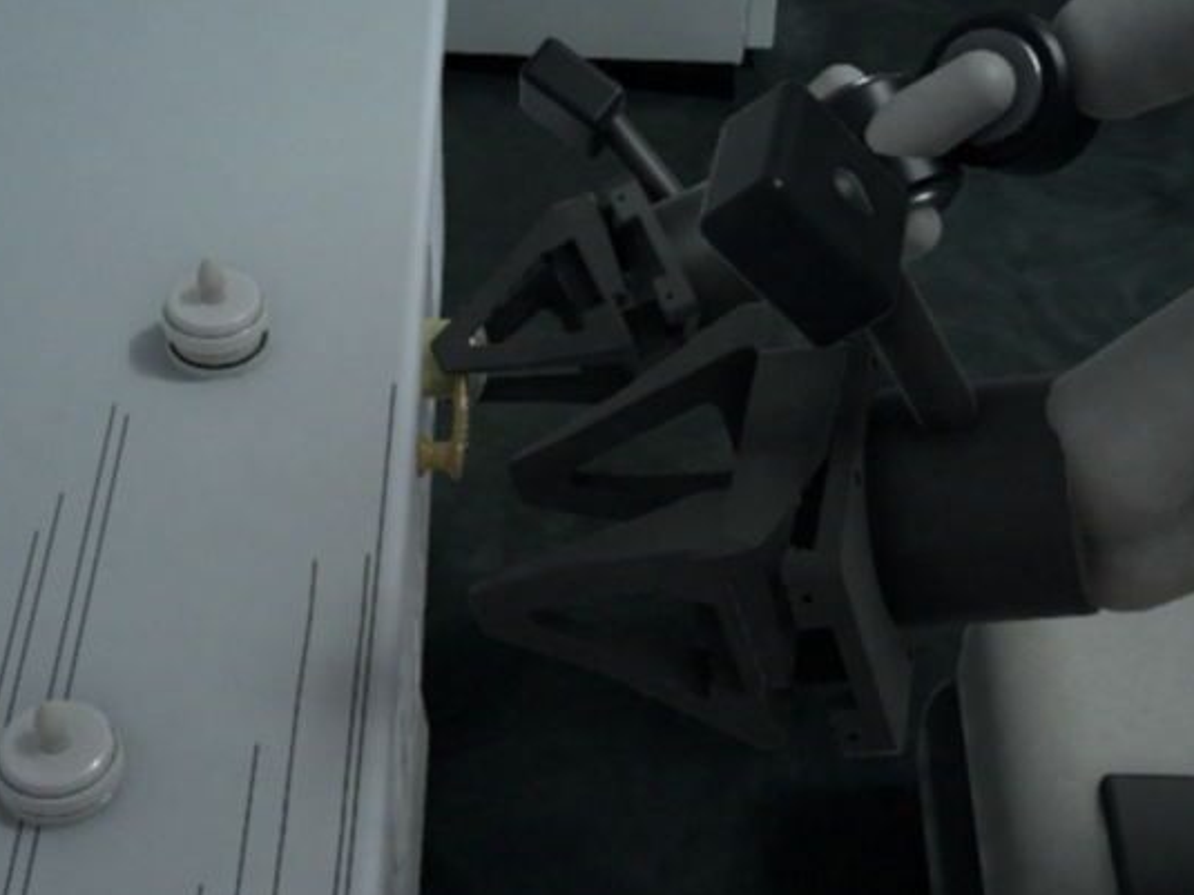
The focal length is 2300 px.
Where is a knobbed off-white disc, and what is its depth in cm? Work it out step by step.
Pixel: (68, 748)
Endpoints: (58, 700), (58, 814)
Span in pixels = 814 - 700 = 114 px
Actual span ≈ 2.6 cm
Depth = focal length × actual span / span in pixels = 2300 × 2.6 / 114 = 52.5 cm
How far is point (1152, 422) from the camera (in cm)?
50.1
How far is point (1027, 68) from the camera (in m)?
0.906
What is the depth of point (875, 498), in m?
0.518
